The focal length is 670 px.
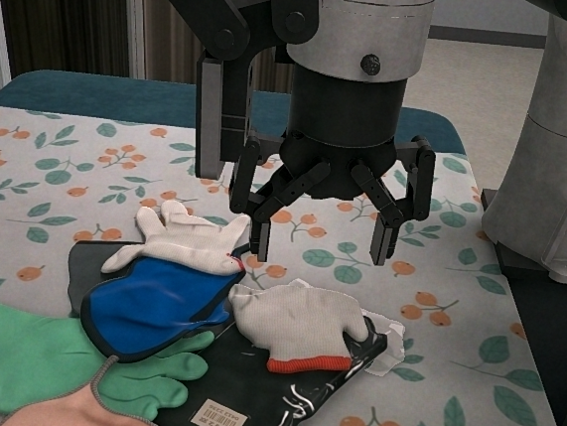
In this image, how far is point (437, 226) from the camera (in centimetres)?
77.6

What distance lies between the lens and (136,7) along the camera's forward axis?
5.629 feet

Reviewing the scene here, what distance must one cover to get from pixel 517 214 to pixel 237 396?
0.38 m

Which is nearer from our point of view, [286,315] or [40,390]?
[40,390]

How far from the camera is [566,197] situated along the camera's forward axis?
0.67m

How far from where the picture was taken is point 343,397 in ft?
1.76

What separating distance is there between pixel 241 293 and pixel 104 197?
246mm

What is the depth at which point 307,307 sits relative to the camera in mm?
595

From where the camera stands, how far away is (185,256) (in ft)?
2.16

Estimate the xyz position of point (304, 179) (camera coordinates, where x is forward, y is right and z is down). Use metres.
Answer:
(0.464, 0.014, -0.023)

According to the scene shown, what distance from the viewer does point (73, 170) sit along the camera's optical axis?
822mm

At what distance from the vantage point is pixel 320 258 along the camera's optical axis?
2.302 ft

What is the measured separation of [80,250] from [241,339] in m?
0.21

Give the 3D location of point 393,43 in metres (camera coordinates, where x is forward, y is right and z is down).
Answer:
(0.391, 0.064, -0.099)

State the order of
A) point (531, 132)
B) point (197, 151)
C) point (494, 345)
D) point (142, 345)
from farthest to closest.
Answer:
point (531, 132), point (494, 345), point (142, 345), point (197, 151)

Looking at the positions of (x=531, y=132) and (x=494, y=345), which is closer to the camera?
(x=494, y=345)

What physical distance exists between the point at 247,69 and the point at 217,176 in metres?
0.03
